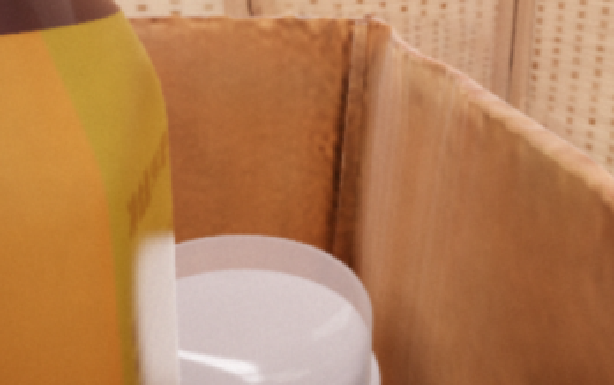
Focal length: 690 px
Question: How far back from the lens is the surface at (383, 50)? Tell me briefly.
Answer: The surface at (383, 50) lies at roughly 23.5cm from the camera.

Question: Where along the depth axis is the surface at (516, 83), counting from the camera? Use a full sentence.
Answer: Relative to the camera, the surface at (516, 83) sits at a depth of 112.7cm.

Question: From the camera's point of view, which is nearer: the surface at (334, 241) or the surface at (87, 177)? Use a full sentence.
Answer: Comparing the surface at (334, 241) and the surface at (87, 177), the smaller distance from the camera belongs to the surface at (87, 177).

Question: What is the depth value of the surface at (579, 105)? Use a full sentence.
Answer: In this image, the depth of the surface at (579, 105) is roughly 103.8cm.

